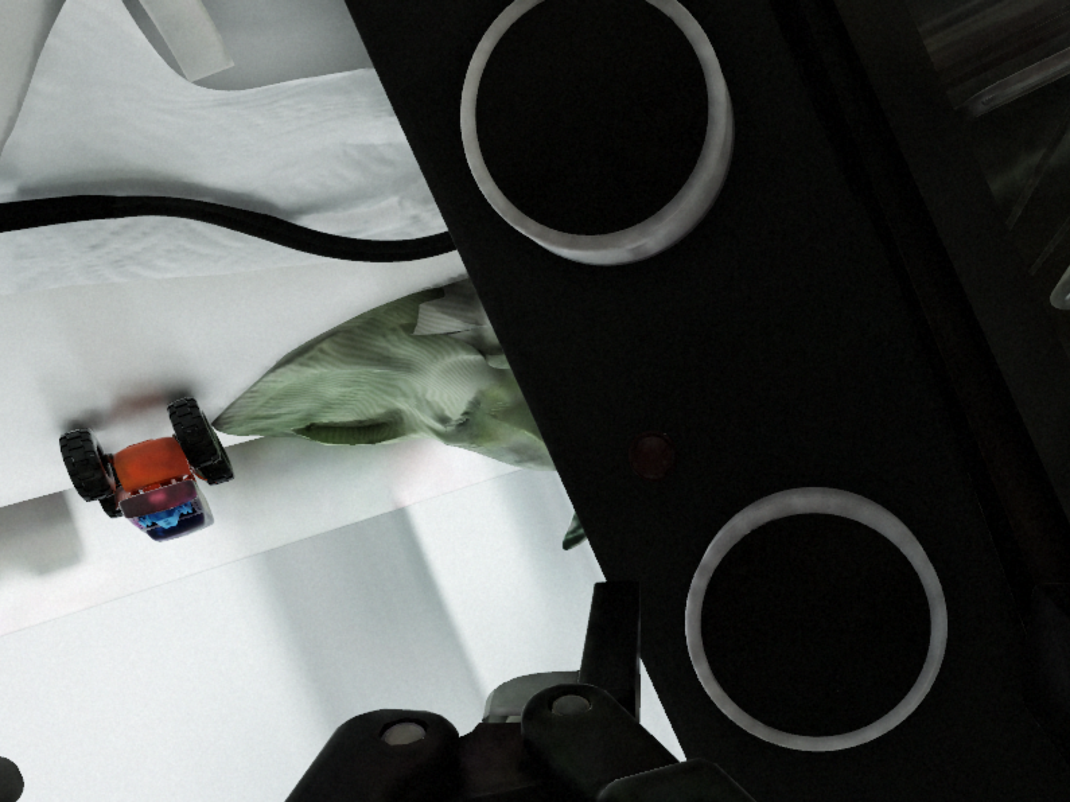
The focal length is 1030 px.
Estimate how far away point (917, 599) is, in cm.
16.3
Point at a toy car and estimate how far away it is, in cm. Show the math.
Pixel: (160, 463)
Edges: (81, 497), (227, 454)
Size in the image = √((227 - 81)² + (497 - 454)²) = 152 px
Actual size ≈ 6.2 cm
Depth = focal length × actual size / size in the image = 1030 × 6.2 / 152 = 42.0 cm
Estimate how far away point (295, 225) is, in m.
0.293
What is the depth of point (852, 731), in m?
0.166
